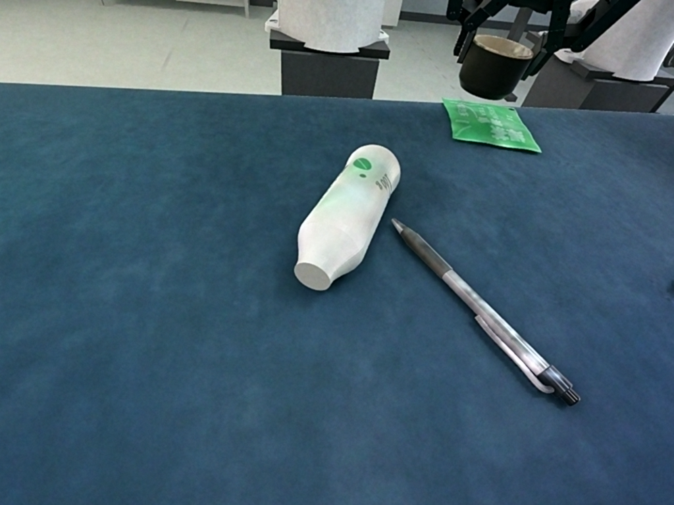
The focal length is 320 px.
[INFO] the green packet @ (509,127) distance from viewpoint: 351 millimeters
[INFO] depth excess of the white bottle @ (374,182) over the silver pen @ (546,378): 41 millimeters
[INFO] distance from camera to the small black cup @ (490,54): 292 millimeters
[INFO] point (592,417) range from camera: 158 millimeters
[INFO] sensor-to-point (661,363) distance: 183 millimeters
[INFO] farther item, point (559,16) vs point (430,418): Point (559,16)
